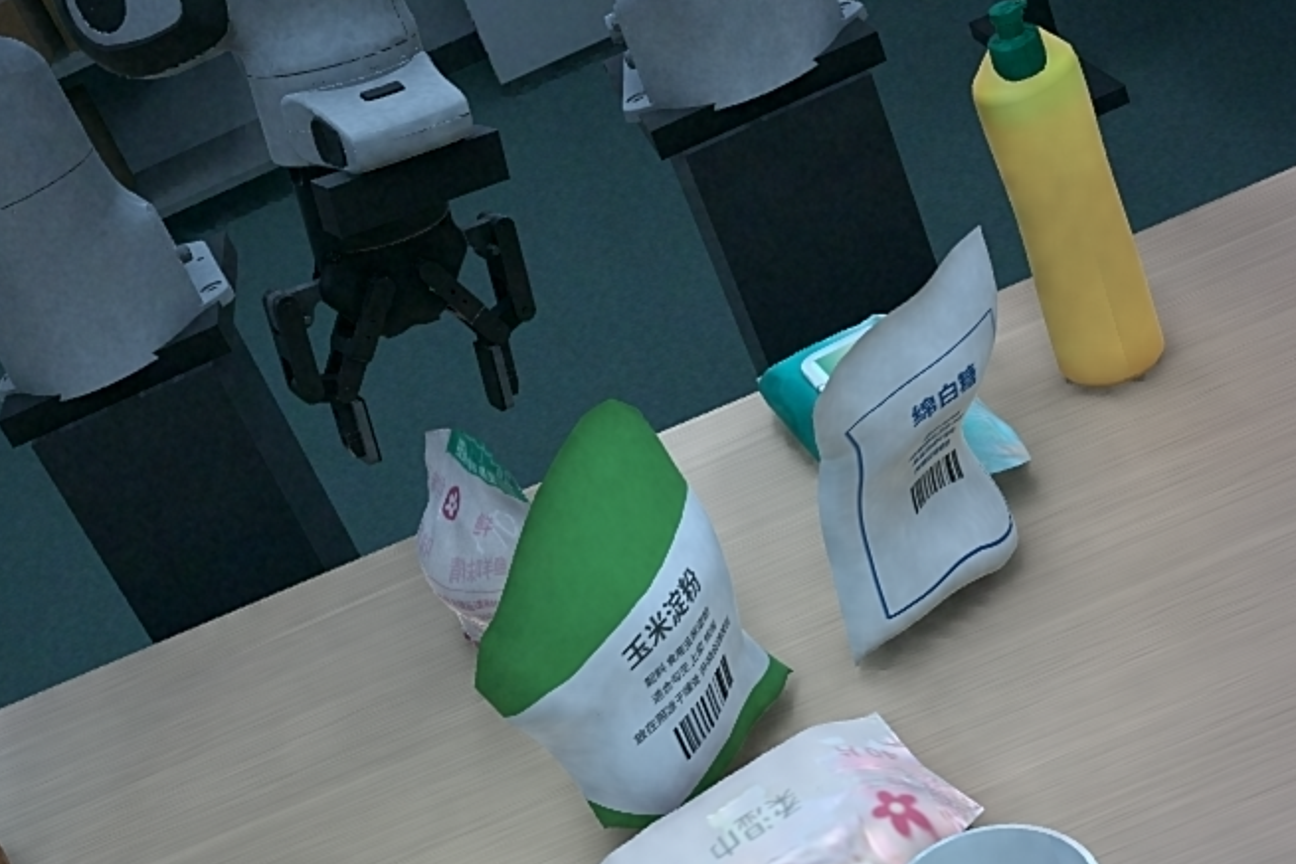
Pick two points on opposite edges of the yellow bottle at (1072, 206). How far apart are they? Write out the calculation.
True size ≈ 5.5 cm
Endpoints: (1019, 224), (1117, 192)
Apparent size = √((1117 - 1019)² + (224 - 192)²) = 103 px
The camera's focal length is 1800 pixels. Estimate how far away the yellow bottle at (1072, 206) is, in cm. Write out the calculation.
Depth = focal length · true size / apparent size = 1800 · 5.5 / 103 = 96.1 cm
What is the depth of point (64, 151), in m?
1.22
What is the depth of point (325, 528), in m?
1.40
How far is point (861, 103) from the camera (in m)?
1.24
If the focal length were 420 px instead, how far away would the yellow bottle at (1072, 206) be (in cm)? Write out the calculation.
Depth = focal length · true size / apparent size = 420 · 5.5 / 103 = 22.4 cm
